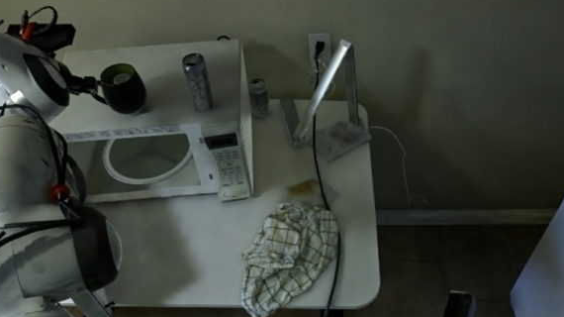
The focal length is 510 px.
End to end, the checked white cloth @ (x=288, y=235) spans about 35 cm.
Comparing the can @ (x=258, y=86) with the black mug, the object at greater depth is the can.
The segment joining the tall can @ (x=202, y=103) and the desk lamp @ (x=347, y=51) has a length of 42 cm.
